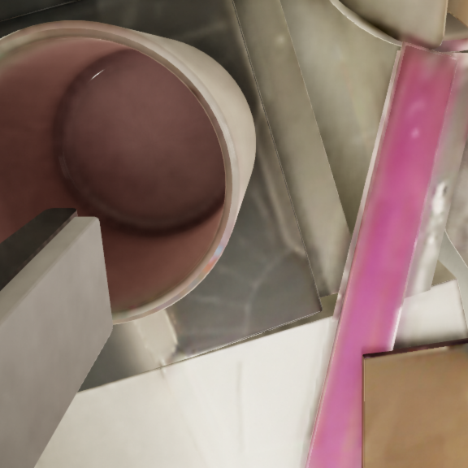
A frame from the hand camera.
Prompt: The point at (x=74, y=23) or the long pink strip at (x=376, y=250) — which is the hand nearer to? Reply in plain English.
Response: Of the two candidates, the point at (x=74, y=23) and the long pink strip at (x=376, y=250), the one nearest the TCP is the point at (x=74, y=23).

Prompt: The point at (x=107, y=268) or the point at (x=320, y=435) — which is the hand nearer to? Reply in plain English.
Response: Of the two candidates, the point at (x=107, y=268) and the point at (x=320, y=435), the one nearest the TCP is the point at (x=107, y=268).

